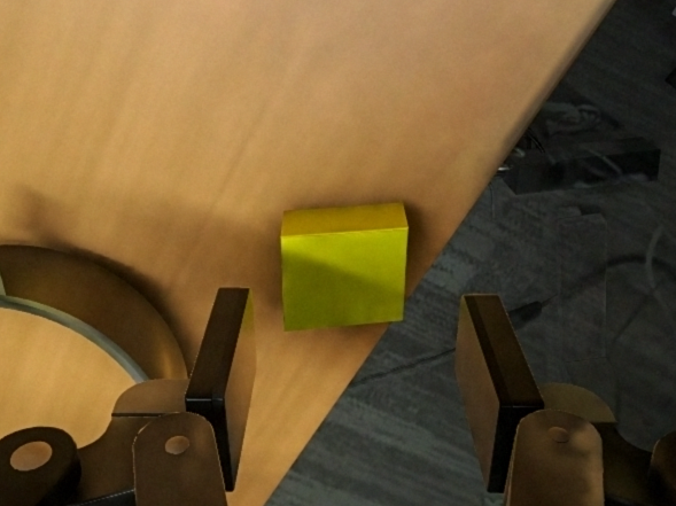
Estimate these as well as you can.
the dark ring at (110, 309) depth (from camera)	0.172m
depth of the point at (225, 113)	0.164m
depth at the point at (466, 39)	0.156m
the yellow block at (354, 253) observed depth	0.165m
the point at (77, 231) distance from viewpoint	0.178m
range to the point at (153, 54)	0.157m
